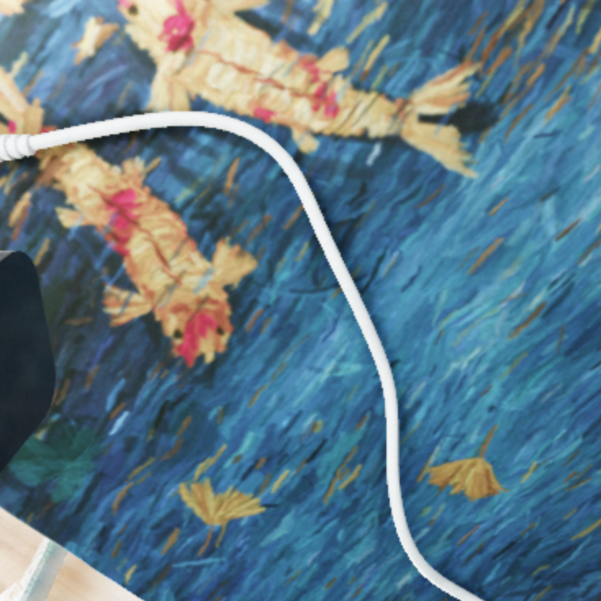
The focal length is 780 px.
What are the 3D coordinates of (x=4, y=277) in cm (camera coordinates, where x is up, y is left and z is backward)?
(0.3, 3.2, -9.4)

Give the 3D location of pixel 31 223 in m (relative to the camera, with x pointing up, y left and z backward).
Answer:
(0.043, 0.141, -0.447)

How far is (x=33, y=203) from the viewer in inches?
17.35

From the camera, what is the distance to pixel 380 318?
456 mm

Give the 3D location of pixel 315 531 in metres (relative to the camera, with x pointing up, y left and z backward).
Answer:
(-0.151, -0.012, -0.537)

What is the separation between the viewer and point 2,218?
0.447 meters

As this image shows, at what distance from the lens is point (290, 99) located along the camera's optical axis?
1.311ft

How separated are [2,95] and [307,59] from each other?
0.502ft

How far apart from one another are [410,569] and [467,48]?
0.353 m

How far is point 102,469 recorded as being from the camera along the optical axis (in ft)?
1.718

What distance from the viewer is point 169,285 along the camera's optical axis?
458mm

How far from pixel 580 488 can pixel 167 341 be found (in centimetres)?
27.9

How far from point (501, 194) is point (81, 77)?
22.4cm

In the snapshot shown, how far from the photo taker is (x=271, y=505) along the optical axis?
1.735 feet

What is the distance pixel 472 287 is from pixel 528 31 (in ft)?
0.479

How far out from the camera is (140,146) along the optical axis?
1.377 ft

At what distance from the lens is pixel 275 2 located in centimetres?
37.7
